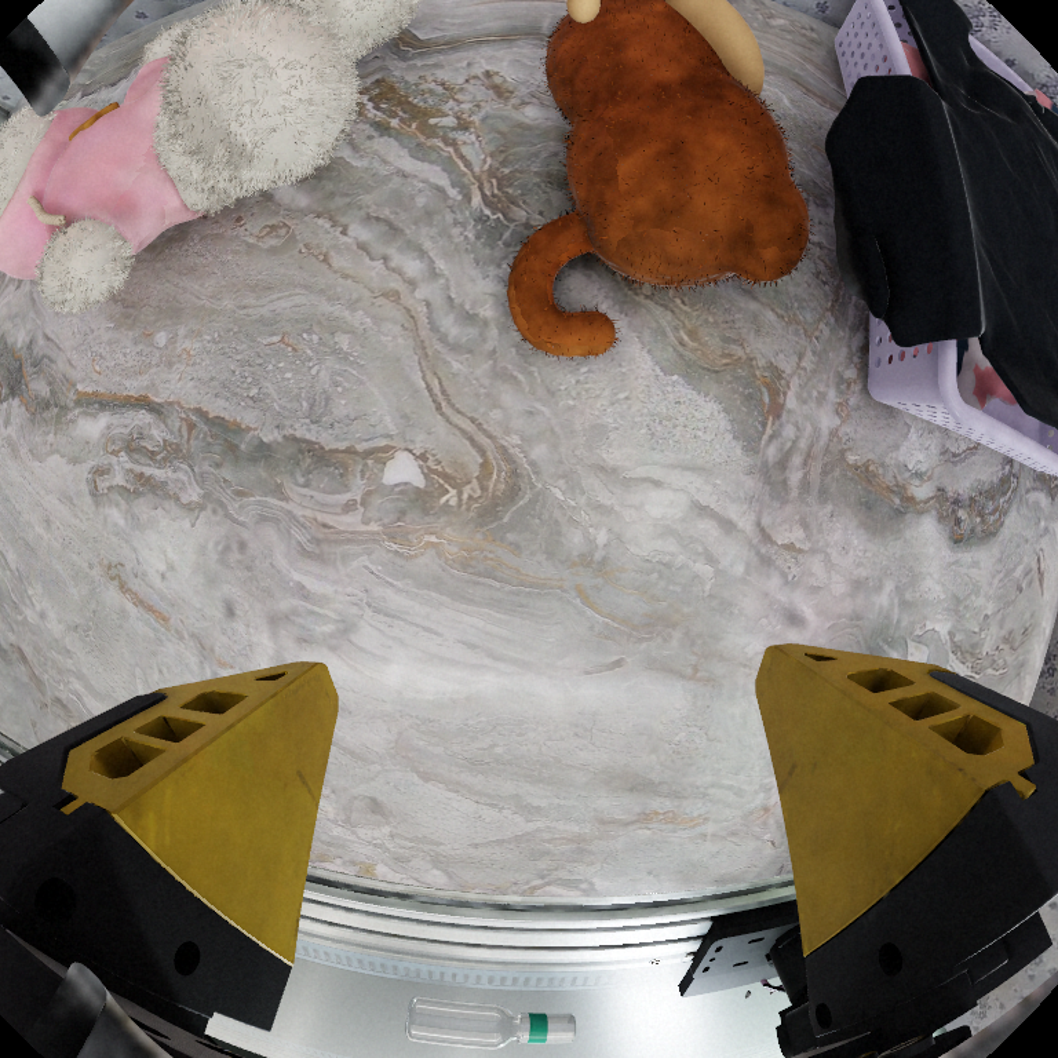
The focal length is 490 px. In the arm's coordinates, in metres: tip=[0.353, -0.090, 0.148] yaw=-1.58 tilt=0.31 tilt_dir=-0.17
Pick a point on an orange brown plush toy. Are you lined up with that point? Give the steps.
Orange brown plush toy: at (667, 70)
Spot straight below the gripper: (527, 546)
Error right in the picture: about 0.065 m
Error up in the picture: about 0.211 m
Picture right, in the arm's axes = (cos(yaw), sin(yaw)) = (cos(-1.58), sin(-1.58)) = (-0.009, -1.000)
Picture up, in the arm's axes = (-sin(yaw), cos(yaw)) = (1.000, -0.009)
Move = error right * picture right + error up * picture up = 0.065 * (-0.009, -1.000) + 0.211 * (1.000, -0.009) = (0.210, -0.067) m
Goal = tip + move = (0.353, -0.090) + (0.210, -0.067) = (0.563, -0.157) m
Length of the move = sqrt(0.210^2 + (-0.067)^2) = 0.220 m
Lined up (within 0.02 m)? 0.220 >= 0.02, so no
